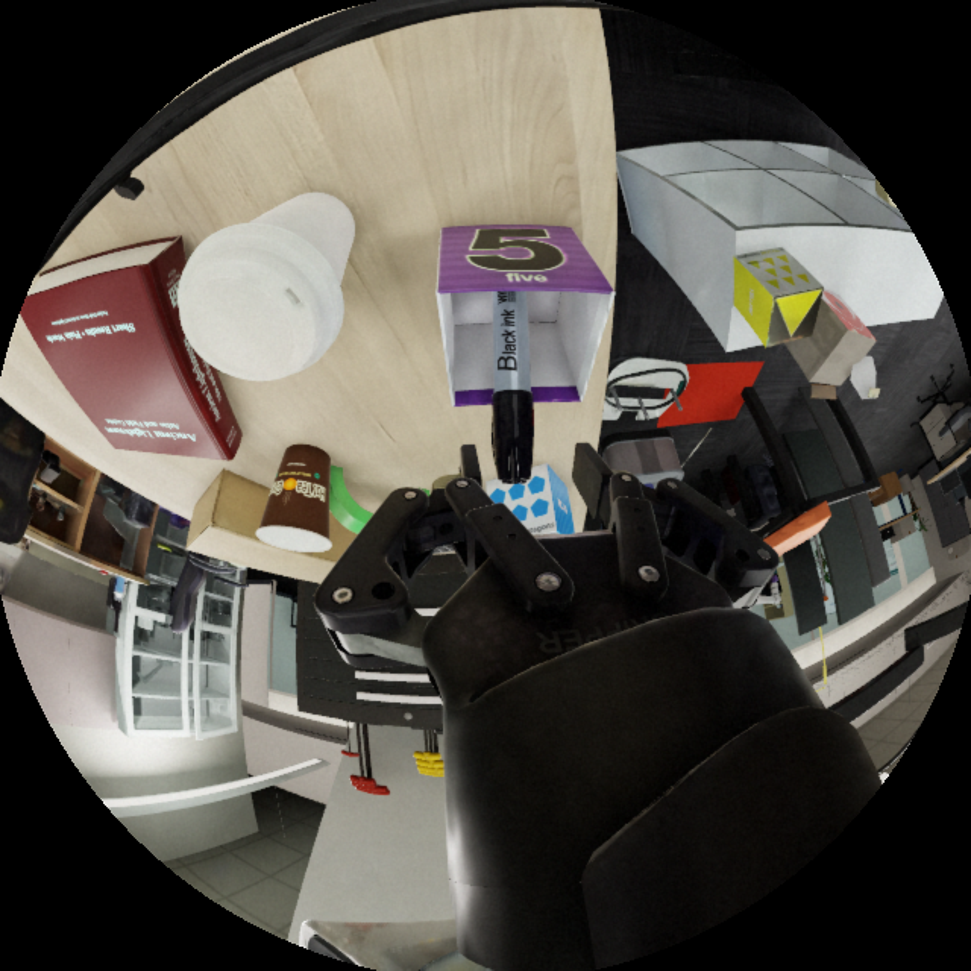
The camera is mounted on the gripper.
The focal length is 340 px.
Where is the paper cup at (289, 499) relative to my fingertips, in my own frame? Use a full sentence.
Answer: In the tool frame, the paper cup at (289, 499) is offset from the fingertips by 8.5 in to the left, 3.8 in down and 5.0 in forward.
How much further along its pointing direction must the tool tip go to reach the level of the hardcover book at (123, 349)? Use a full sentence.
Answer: The forward distance from the fingertips along the gripper's pointing direction to the hardcover book at (123, 349) is 1.6 in.
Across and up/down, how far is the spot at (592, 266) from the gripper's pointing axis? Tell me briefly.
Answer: Move 1.4 in to the right and 3.9 in up.
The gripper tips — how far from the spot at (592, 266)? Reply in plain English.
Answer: Straight-line range from the fingertips to the spot at (592, 266): 4.2 in.
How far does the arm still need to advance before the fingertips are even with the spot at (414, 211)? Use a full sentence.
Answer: Along the tool axis, the spot at (414, 211) sits beyond the tool tip by 2.4 in.
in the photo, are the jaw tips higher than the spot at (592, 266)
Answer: No.
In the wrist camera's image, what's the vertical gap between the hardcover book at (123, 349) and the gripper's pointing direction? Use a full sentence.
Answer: In end-effector coordinates, the vertical delta from the gripper's pointing axis to the hardcover book at (123, 349) is 3.7 in up.
